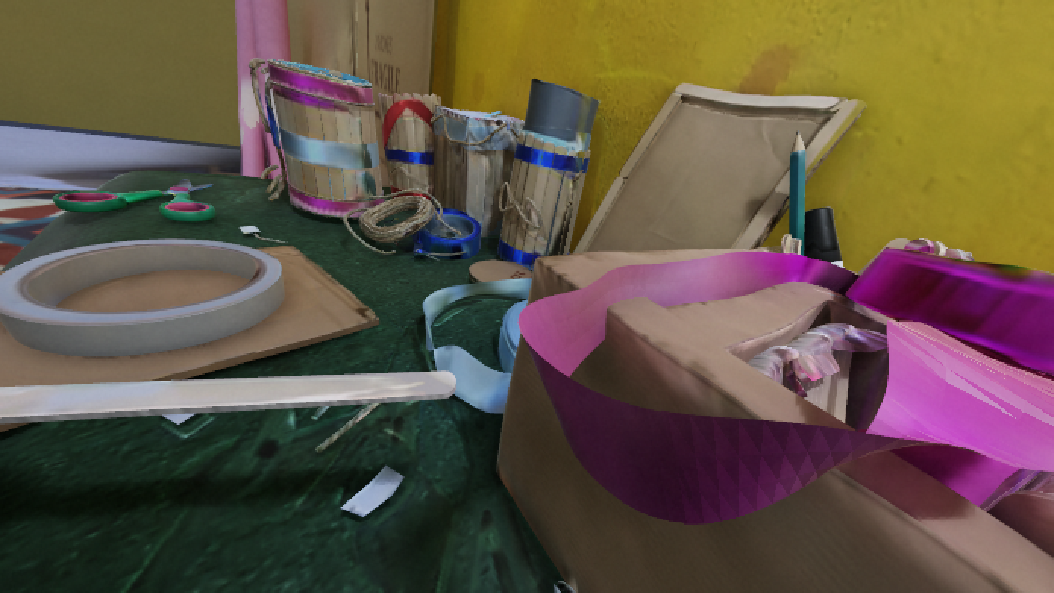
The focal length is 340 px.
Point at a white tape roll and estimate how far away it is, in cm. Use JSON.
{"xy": [35, 285], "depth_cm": 15.6}
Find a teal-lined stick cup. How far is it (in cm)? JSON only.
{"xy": [332, 125], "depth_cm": 29.9}
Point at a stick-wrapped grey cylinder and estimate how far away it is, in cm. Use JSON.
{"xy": [545, 210], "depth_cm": 31.4}
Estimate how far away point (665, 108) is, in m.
0.263
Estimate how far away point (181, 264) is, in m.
0.210
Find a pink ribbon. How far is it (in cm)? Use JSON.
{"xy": [696, 463], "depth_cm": 4.3}
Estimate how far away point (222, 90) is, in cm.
149.8
